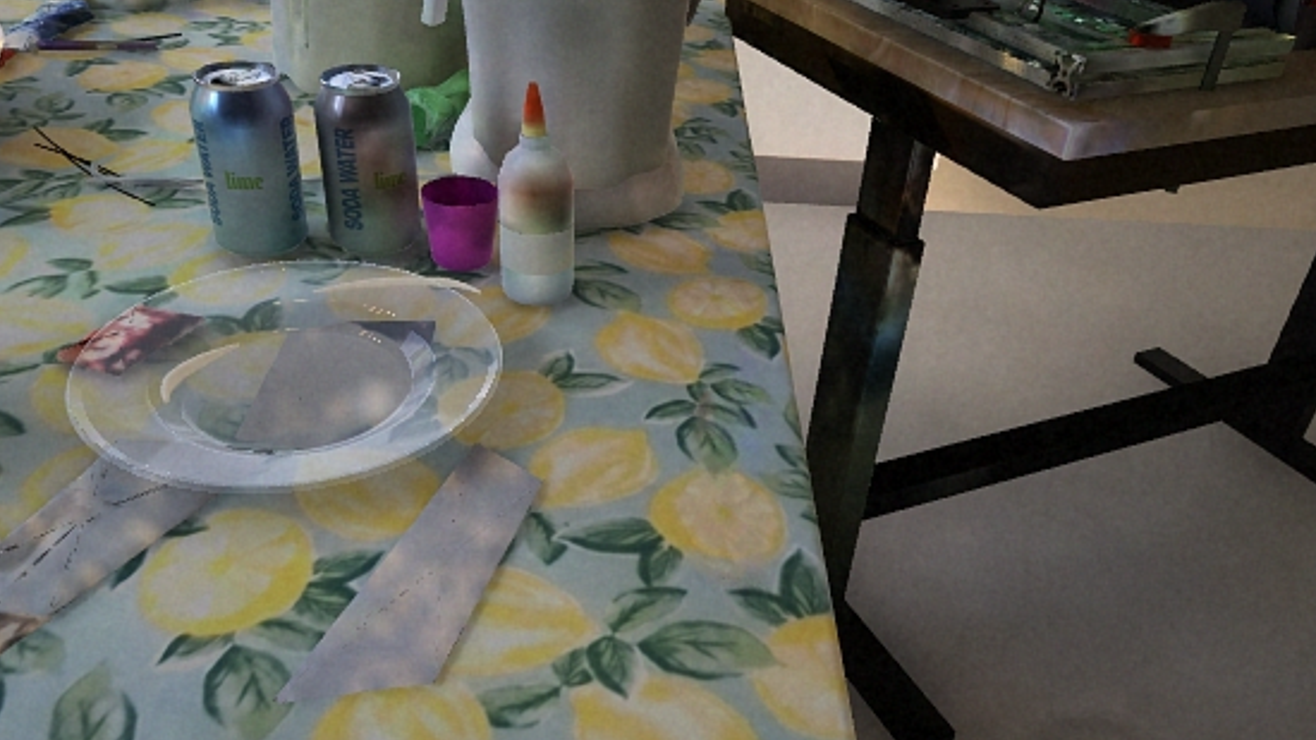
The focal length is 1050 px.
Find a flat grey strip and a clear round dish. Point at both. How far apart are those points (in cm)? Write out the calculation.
Flat grey strip: pixel (113, 518), depth ≈ 50.8 cm
Clear round dish: pixel (302, 365), depth ≈ 63.1 cm
Difference in the image plane ≈ 9.5 cm
Depth difference = 63.1 − 50.8 = 12.3 cm
Distance = √(difference in the image plane² + depth difference²) = √(9.5² + 12.3²) = 15.5 cm
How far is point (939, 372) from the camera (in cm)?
211.5
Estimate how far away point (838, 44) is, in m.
1.152
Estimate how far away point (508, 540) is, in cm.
51.8
